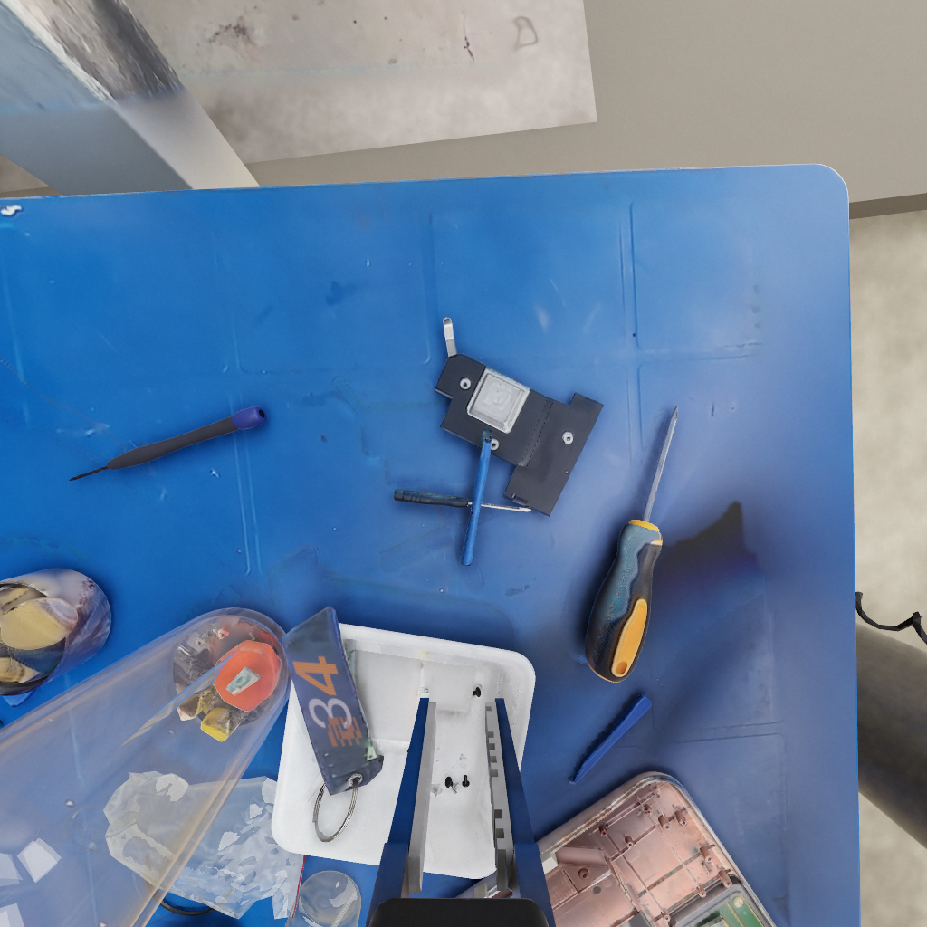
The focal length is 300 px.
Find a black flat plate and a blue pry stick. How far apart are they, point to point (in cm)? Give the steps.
Black flat plate: pixel (549, 453), depth ~ 17.6 cm
Blue pry stick: pixel (468, 549), depth ~ 17.2 cm
Offset in the image plane ~ 7.3 cm
Depth offset = 17.6 - 17.2 = 0.4 cm
Total distance = sqrt(offset in the image plane**2 + depth offset**2) = sqrt(7.3**2 + 0.4**2) = 7.3 cm
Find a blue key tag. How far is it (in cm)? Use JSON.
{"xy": [338, 692], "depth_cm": 16.1}
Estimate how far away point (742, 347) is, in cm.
18.0
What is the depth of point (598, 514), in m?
0.182
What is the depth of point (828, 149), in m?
0.865
